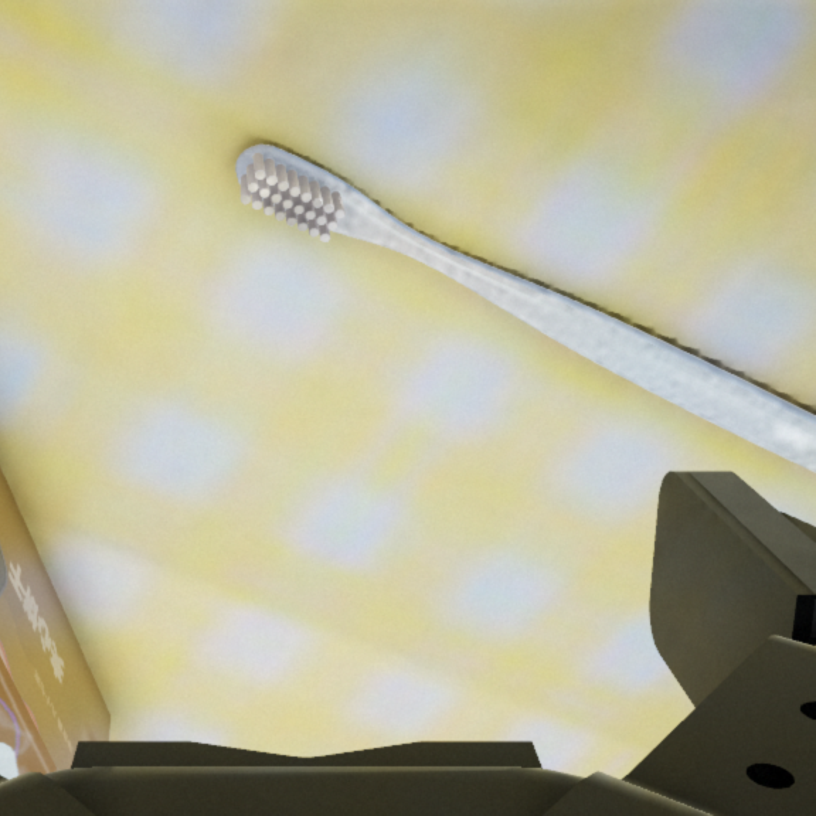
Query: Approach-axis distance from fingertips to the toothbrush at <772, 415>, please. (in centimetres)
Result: 18cm
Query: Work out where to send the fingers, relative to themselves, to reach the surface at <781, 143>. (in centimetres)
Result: right by 12cm, then up by 4cm, then forward by 16cm
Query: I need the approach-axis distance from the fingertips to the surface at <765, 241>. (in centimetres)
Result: 17cm
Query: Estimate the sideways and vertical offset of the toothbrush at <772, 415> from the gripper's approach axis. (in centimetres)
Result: right by 13cm, then down by 4cm
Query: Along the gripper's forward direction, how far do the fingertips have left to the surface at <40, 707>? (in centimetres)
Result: 16cm
